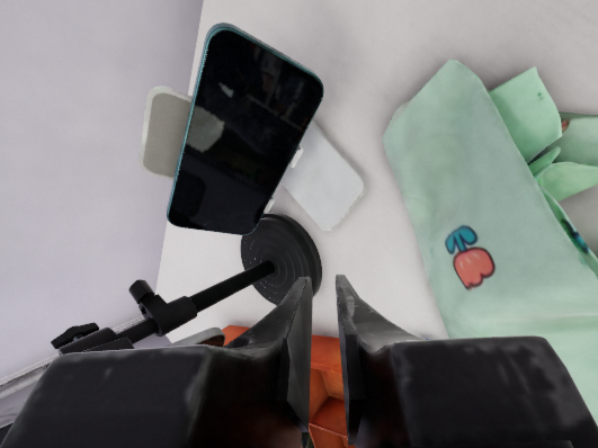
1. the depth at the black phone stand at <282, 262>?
30 centimetres.
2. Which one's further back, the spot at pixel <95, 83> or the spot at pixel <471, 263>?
The spot at pixel <95, 83>.
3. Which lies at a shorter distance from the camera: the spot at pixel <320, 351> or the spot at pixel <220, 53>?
The spot at pixel <220, 53>.
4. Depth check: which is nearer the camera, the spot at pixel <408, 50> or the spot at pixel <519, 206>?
The spot at pixel <519, 206>.
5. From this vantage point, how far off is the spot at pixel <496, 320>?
17 centimetres.
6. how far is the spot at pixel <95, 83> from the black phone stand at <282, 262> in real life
26 centimetres.
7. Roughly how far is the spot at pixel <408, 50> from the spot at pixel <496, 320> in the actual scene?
19 centimetres.
